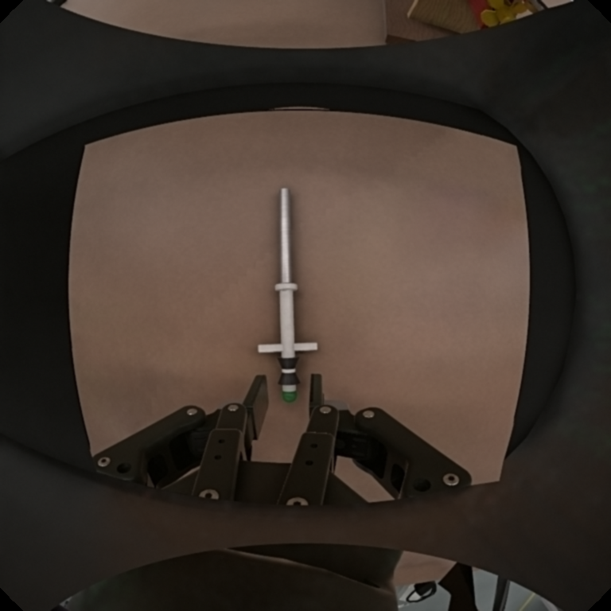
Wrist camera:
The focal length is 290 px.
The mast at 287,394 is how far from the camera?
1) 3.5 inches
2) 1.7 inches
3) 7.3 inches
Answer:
3) 7.3 inches
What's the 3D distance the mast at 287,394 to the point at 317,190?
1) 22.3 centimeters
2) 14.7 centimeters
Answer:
2) 14.7 centimeters
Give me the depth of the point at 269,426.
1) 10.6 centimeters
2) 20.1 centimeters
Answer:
2) 20.1 centimeters
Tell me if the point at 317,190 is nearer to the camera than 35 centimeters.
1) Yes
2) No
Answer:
1) Yes
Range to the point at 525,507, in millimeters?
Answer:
11 millimeters
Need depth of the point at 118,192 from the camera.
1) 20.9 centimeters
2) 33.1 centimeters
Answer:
1) 20.9 centimeters
